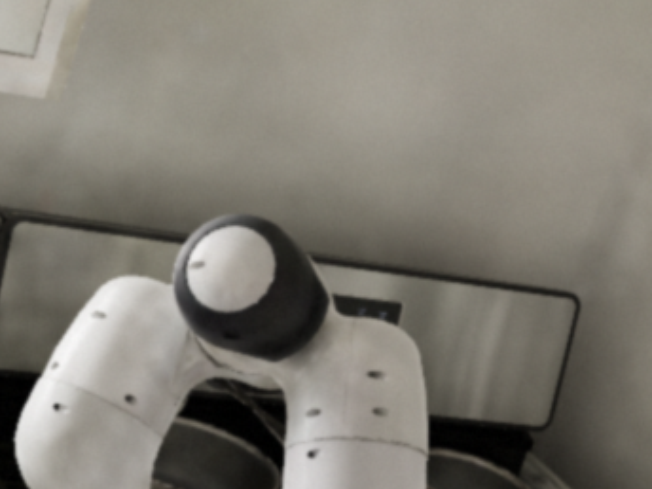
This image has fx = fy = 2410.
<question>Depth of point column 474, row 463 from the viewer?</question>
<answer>9.1 feet</answer>
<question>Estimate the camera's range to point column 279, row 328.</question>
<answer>6.0 feet</answer>
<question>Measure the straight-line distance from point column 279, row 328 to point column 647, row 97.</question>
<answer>4.2 feet</answer>
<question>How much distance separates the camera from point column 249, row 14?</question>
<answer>8.9 feet</answer>
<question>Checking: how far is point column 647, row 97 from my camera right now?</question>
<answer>9.9 feet</answer>
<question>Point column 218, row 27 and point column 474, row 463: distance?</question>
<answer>1.9 feet</answer>
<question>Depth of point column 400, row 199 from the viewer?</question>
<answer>9.6 feet</answer>
